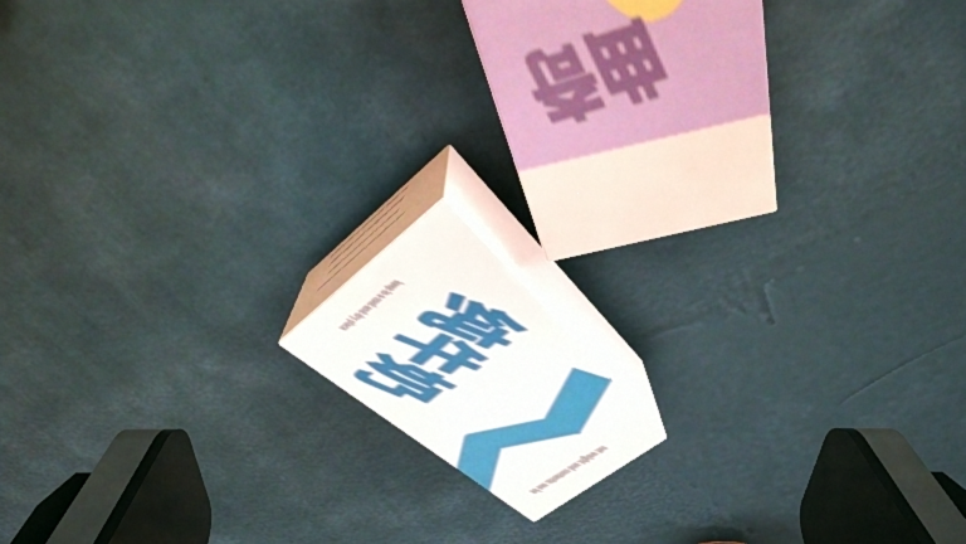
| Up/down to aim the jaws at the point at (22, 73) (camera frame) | Up. |
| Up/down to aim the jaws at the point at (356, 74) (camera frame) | Up. |
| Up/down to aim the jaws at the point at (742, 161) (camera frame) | Up. |
